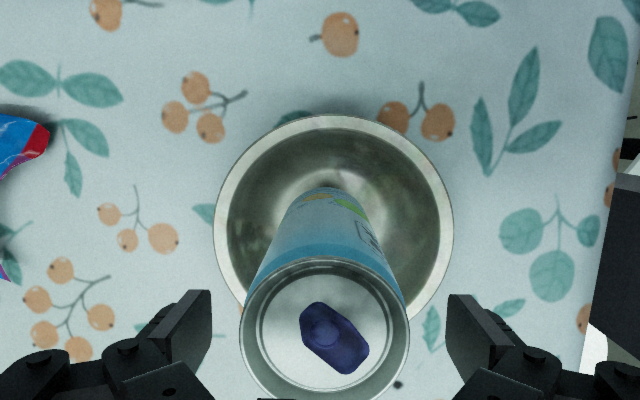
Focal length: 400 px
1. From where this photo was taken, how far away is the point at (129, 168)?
26.6 centimetres from the camera.
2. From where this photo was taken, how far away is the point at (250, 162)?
Looks like 21.9 centimetres.
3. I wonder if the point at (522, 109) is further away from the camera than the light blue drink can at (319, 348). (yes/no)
Yes
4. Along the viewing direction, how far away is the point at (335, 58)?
It's roughly 25.2 centimetres from the lens.
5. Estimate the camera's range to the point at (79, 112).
It's 25.9 centimetres away.
